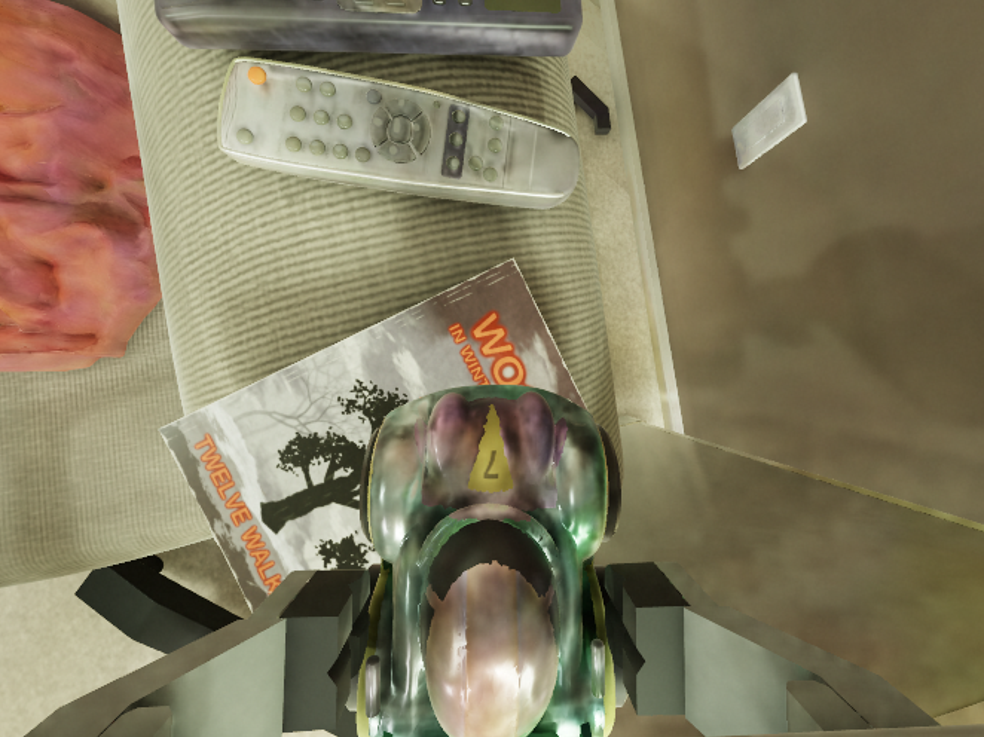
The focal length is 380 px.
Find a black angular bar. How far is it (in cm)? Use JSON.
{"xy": [583, 97], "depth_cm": 93.3}
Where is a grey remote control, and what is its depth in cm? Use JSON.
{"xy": [437, 128], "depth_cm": 18.2}
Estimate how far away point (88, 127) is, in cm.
38.0
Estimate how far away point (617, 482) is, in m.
0.088
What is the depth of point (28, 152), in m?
0.355
